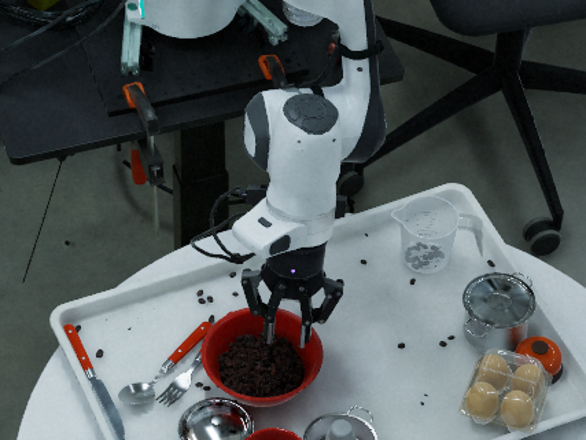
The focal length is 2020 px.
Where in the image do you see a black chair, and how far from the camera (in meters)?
[493, 80], 4.023 meters

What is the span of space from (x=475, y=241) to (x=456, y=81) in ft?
4.305

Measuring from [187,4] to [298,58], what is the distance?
7.27 inches

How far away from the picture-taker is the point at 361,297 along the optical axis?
285.3cm

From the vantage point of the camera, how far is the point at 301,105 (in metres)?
2.474

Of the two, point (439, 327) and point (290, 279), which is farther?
point (439, 327)

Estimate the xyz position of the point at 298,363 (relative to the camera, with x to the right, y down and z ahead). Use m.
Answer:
(0.007, 0.194, 2.737)

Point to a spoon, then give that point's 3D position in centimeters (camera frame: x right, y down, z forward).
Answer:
(140, 393), at (-20.5, 23.4, 272.4)

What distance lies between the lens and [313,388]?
8.993ft

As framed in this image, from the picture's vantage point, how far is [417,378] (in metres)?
2.756

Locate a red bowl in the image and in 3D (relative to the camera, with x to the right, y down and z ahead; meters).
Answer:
[244, 325], at (-0.066, 0.144, 2.766)

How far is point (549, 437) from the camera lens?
2.700m

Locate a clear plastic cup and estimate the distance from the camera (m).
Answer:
[422, 227], 2.911 m

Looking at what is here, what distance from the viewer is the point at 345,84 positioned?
2578mm

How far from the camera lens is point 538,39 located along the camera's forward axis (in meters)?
4.295

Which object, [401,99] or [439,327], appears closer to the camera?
[439,327]

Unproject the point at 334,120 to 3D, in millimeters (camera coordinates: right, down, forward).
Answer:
(50, -121, 2467)

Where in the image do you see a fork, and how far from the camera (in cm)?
[180, 380], 274.1 cm

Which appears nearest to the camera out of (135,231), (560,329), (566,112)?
(560,329)

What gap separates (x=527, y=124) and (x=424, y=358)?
1250 mm

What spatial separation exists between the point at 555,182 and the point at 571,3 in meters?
0.486

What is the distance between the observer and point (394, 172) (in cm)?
402.2
